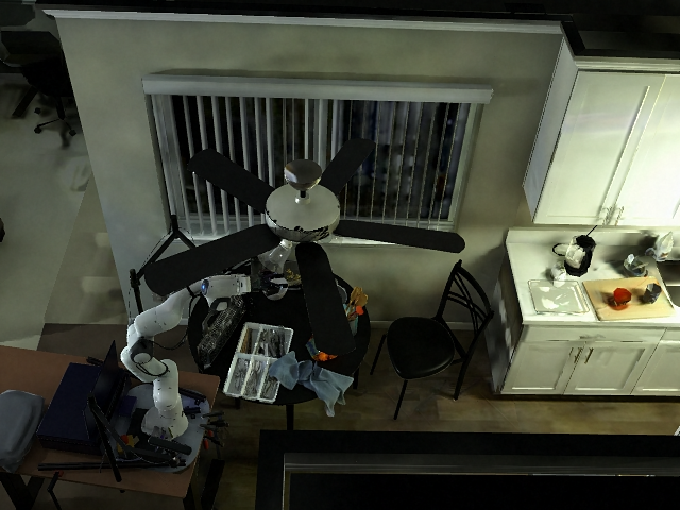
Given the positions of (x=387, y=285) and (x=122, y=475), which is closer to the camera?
(x=122, y=475)

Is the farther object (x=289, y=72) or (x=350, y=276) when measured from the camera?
(x=350, y=276)

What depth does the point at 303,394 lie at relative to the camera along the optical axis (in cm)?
418.7

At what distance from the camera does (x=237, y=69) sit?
3943 millimetres

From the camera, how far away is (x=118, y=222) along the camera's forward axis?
4.705m

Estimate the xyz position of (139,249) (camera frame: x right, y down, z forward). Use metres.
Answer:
(-1.267, -0.037, 4.873)

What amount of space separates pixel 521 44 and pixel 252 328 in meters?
2.146

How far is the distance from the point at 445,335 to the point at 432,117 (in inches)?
55.42

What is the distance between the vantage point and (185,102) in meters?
4.112

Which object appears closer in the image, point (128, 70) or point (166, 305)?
point (166, 305)

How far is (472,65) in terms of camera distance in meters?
3.941

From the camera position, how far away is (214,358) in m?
4.309

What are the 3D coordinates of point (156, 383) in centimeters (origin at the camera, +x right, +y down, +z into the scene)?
(-82.9, 57.9, 348.4)

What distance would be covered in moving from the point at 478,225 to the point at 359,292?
3.044 ft

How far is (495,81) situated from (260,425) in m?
2.531

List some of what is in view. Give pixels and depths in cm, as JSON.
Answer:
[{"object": "chair", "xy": [405, 341], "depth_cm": 480.6}, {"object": "ceiling fan blades", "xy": [181, 276], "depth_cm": 287.7}, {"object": "white cutlery tray", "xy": [234, 363], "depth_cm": 428.0}, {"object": "dark box", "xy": [51, 444], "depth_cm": 365.6}, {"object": "vertical blinds", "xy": [264, 84], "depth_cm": 394.6}]

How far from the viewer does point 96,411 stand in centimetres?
312.9

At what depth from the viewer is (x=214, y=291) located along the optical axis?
10.290ft
